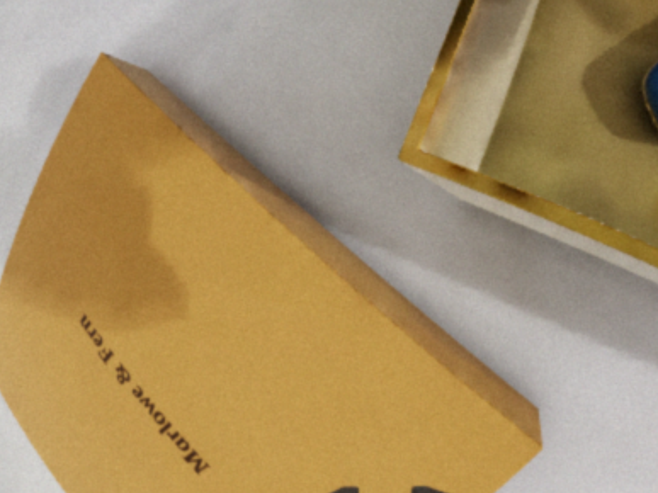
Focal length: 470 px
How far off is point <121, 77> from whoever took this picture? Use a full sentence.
The depth of point <121, 77> is 21.7 centimeters.
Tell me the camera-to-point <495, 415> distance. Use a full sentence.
Measured from the camera, point <495, 415> is 15.3 centimeters away.
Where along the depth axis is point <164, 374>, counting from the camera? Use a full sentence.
The depth of point <164, 374> is 21.0 centimeters.
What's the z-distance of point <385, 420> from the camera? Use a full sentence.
In this image, the depth of point <385, 420> is roughly 16.9 centimeters.
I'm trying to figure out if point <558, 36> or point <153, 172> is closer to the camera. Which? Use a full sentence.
For point <558, 36> versus point <153, 172>, closer to the camera is point <558, 36>.
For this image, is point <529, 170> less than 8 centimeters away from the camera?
No.
